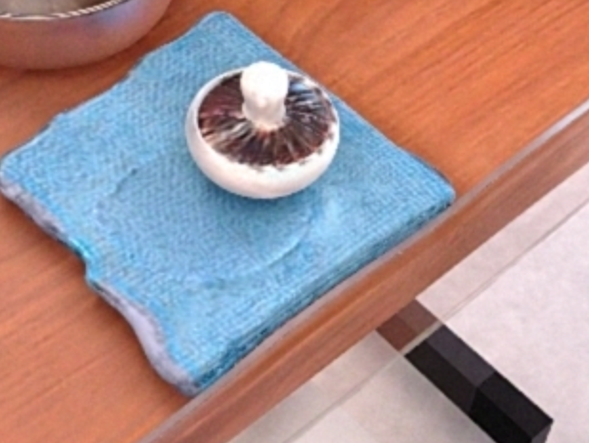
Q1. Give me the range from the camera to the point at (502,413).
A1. 1199 millimetres

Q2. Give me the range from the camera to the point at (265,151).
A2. 419 millimetres

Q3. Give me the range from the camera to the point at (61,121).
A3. 454 millimetres

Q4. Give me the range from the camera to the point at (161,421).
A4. 402 millimetres

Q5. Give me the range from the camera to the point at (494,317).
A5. 1314 millimetres

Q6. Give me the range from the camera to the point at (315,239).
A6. 432 millimetres

